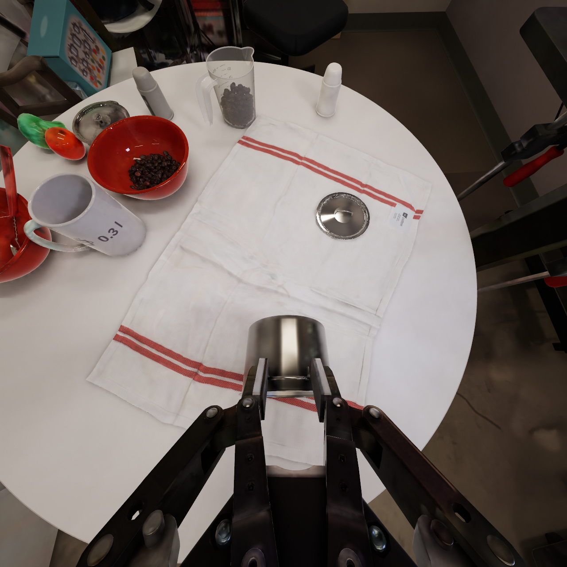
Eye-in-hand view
Operator: The white mug located at [108, 231] and the red bowl located at [107, 157]: distance? Roughly is fine.
Robot: Around 16 cm
Operator: What's the distance to the clear plastic jug located at [239, 74] from the camera position? Roughly is fine.
Robot: Around 37 cm
Operator: Can you tell how far the red bowl located at [107, 157] is from the camera? Roughly is fine.
Robot: Around 33 cm
Operator: What's the z-distance of the grey small cylinder located at [148, 95] from the camera? Roughly is fine.
Robot: Around 35 cm
Operator: whether the spot at [303, 7] is farther from the viewer than the white mug located at [108, 231]
Answer yes or no.
Robot: Yes
